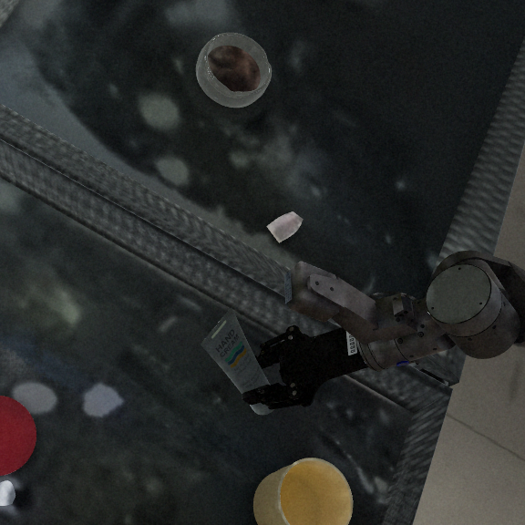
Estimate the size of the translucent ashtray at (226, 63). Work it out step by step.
Physical size ≈ 10.2 cm
Opposite edges: (206, 43), (259, 96)
Size in the image = √((259 − 206)² + (96 − 43)²) = 75 px
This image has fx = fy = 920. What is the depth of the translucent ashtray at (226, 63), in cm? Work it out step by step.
Distance from the camera = focal length × physical size / size in the image = 920 × 10.2 / 75 = 125.1 cm
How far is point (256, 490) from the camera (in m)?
1.08
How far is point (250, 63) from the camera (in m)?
1.29
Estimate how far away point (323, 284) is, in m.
0.88
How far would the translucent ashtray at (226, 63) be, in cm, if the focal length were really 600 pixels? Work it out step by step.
Distance from the camera = focal length × physical size / size in the image = 600 × 10.2 / 75 = 81.6 cm
